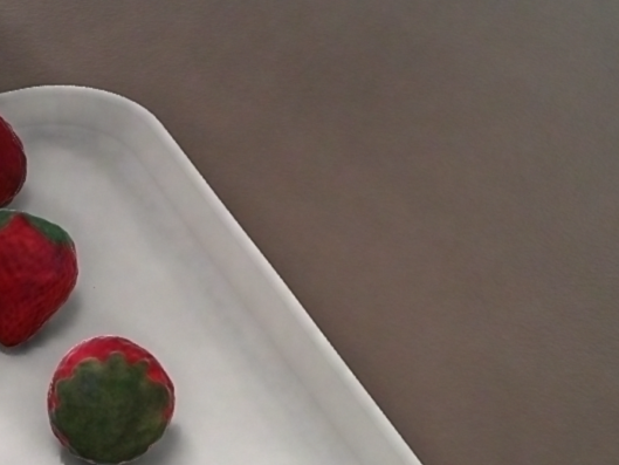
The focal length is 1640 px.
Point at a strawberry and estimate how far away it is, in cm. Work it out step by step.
Position in the image: (19, 272)
Edge pixels: (9, 209), (31, 337)
Size in pixels = √((31 - 9)² + (337 - 209)²) = 130 px
Actual size ≈ 3.5 cm
Distance from the camera = focal length · actual size / size in pixels = 1640 · 3.5 / 130 = 44.2 cm
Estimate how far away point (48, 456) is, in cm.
41.8
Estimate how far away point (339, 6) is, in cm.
59.7
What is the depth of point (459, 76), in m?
0.569
